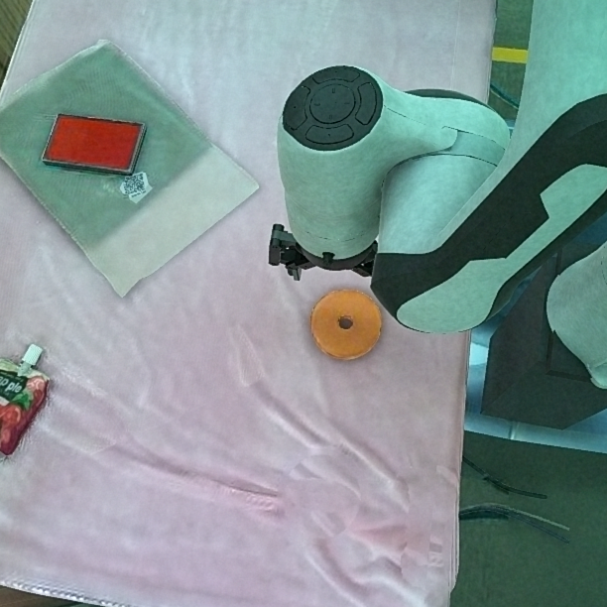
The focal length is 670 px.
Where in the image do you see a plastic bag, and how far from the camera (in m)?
(184,199), 0.910 m

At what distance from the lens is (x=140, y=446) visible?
804 mm

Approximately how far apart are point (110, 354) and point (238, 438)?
199 mm

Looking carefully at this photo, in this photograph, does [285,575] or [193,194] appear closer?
[285,575]

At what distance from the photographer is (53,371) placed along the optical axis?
2.778ft

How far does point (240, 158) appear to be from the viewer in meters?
0.93

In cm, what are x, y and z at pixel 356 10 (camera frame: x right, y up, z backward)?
(7.9, 43.7, -100.1)

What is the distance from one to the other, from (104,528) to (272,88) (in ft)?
2.06

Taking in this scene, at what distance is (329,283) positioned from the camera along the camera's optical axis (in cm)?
86.3

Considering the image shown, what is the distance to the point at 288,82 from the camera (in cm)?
96.7

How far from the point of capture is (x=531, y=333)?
2.885 ft

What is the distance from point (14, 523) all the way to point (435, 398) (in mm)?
522

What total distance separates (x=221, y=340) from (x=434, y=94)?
44.7cm

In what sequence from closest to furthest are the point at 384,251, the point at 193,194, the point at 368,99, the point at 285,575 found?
1. the point at 368,99
2. the point at 384,251
3. the point at 285,575
4. the point at 193,194

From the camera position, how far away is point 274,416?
0.81 m

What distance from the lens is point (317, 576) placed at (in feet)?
2.46

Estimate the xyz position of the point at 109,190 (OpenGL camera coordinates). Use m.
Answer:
(-0.264, 0.153, -0.911)

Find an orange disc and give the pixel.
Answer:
(350, 338)
